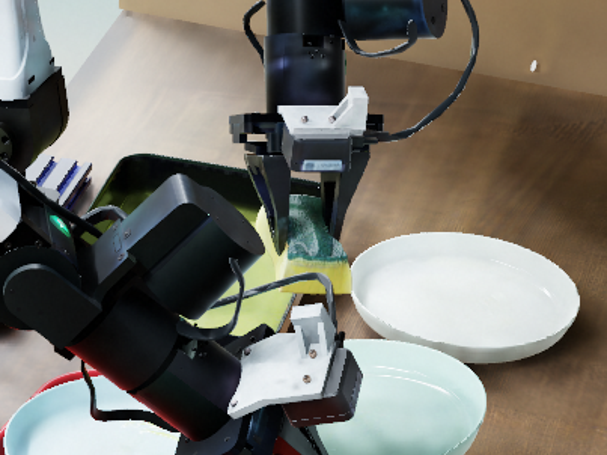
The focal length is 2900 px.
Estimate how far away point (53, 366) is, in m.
2.164
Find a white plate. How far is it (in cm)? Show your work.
Position in the image: (423, 306)
Edges: (352, 297), (579, 297)
Size in the image = 579 - 352 = 227 px
Physical size: about 18.1 cm
Depth = focal length * physical size / size in the image = 2900 * 18.1 / 227 = 231.2 cm
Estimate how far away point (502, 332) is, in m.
2.279
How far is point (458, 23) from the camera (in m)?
2.708
